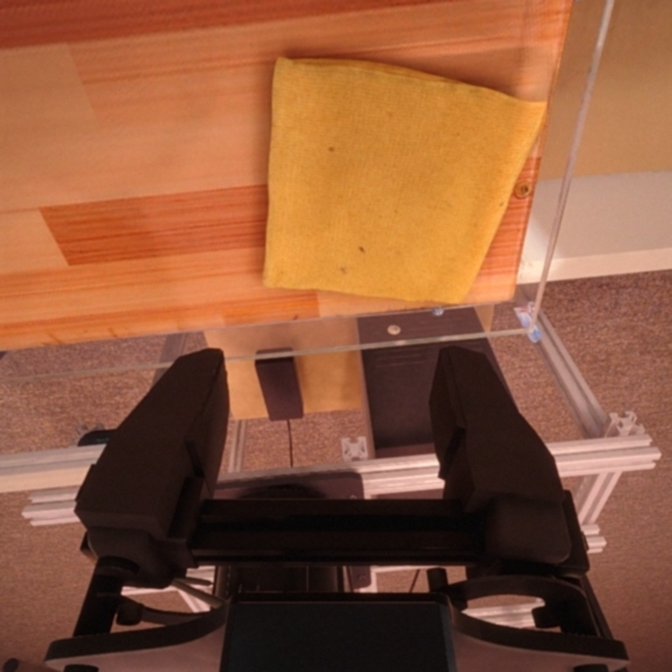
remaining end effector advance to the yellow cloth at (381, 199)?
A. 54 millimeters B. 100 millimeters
B.
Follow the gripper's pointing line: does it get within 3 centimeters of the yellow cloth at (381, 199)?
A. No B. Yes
B.
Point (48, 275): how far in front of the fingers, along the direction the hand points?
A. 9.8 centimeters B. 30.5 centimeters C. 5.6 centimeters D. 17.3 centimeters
A.
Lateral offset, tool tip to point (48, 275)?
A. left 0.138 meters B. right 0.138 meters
A.
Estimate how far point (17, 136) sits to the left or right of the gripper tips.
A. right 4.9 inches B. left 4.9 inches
B.
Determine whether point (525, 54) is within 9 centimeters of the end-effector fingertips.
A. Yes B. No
B.
